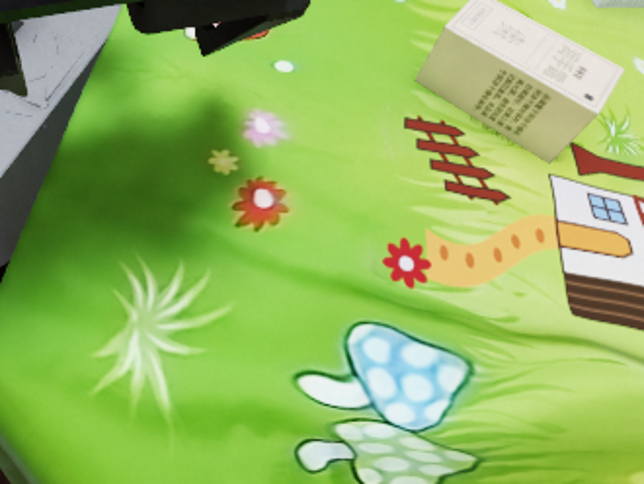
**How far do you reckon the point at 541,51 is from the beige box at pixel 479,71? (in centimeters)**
3.6

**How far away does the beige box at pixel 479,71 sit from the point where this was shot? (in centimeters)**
38.8

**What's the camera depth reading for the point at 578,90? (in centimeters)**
37.6

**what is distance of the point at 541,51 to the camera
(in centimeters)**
38.7

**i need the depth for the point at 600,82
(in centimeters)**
38.5

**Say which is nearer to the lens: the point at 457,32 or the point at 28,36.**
point at 457,32

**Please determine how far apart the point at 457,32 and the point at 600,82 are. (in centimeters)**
8.3

